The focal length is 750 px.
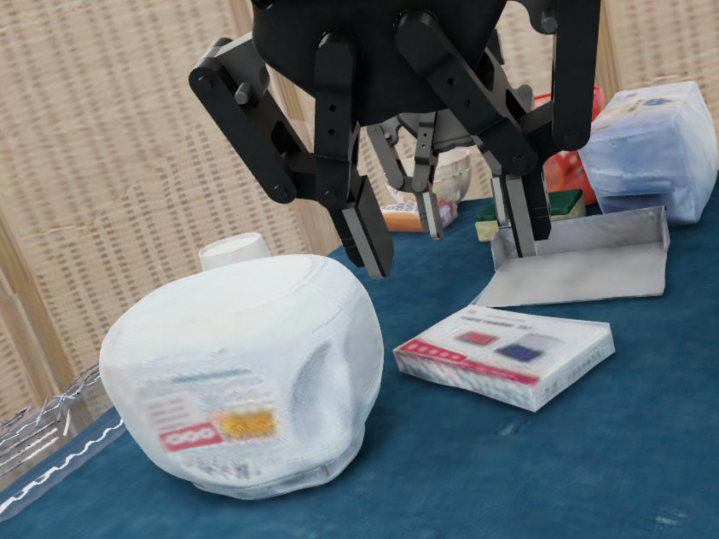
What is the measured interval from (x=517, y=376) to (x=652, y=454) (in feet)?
0.32

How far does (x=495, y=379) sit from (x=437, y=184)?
485 mm

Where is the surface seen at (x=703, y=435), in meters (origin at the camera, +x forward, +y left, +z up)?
(0.407, -0.186, -0.090)

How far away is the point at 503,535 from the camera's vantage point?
0.38 metres

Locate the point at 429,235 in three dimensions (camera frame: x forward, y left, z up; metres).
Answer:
(0.912, -0.085, 0.041)

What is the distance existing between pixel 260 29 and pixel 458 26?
0.06 meters

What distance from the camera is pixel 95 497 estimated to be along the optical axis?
1.709 ft

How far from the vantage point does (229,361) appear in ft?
1.36

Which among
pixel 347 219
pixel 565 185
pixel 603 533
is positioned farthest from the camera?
pixel 565 185

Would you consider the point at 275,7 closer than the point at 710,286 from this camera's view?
Yes

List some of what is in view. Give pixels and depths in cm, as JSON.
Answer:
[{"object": "grey folded board", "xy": [620, 254], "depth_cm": 67.9}, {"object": "clear bottle", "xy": [58, 443], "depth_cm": 53.9}, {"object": "large white plastic container", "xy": [300, 366], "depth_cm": 41.4}]

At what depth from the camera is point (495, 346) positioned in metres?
0.53

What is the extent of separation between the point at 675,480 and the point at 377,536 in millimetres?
155

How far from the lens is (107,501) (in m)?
0.51

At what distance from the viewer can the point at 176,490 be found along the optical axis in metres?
0.50

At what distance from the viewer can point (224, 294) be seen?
0.45 meters

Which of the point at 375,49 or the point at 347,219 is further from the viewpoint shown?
the point at 347,219

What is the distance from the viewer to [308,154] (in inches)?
11.38
